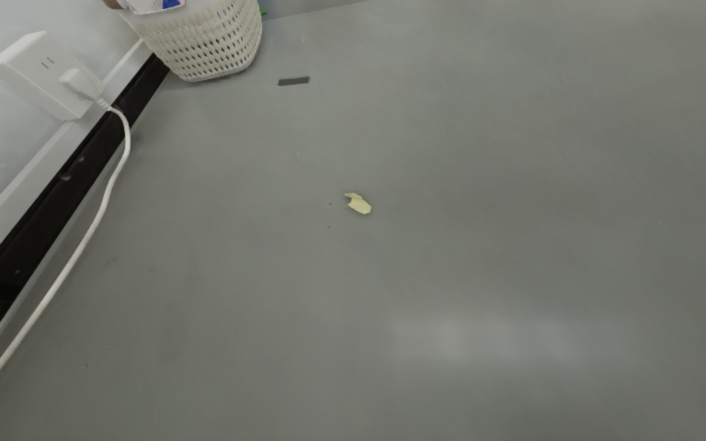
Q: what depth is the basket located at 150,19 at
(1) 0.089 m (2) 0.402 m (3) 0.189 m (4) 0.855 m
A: (2) 0.402 m
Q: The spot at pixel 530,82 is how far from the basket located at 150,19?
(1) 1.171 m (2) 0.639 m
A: (2) 0.639 m
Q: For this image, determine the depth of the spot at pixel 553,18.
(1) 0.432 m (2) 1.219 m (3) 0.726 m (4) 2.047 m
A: (1) 0.432 m
